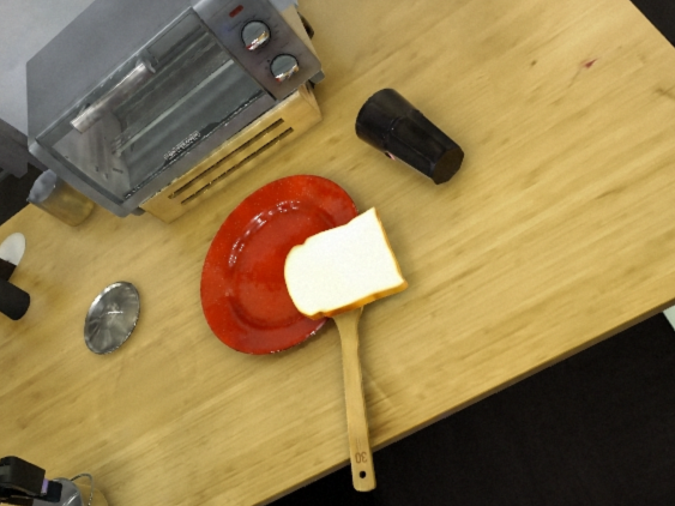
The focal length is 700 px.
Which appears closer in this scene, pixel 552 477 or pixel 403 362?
pixel 403 362

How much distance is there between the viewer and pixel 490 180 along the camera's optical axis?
32.89 inches

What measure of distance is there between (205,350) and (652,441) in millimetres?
906

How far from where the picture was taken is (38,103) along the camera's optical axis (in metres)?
0.98

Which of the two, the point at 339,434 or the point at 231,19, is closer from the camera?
the point at 339,434

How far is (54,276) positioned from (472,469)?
94.1 centimetres

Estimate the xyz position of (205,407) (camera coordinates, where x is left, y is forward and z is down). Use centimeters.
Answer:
(17.4, 91.4, 20.3)

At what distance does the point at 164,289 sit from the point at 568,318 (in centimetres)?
59.1

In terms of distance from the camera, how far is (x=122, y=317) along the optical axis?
105.8 centimetres

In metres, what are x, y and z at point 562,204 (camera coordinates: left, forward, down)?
(-0.244, 0.777, -0.053)

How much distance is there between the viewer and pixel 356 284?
2.670ft

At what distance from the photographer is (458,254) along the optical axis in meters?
0.82

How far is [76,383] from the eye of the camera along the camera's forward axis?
41.85 inches

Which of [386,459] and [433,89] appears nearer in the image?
[433,89]

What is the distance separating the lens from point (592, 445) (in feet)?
4.64

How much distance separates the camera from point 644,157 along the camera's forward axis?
75.2 centimetres

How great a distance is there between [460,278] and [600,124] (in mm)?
229
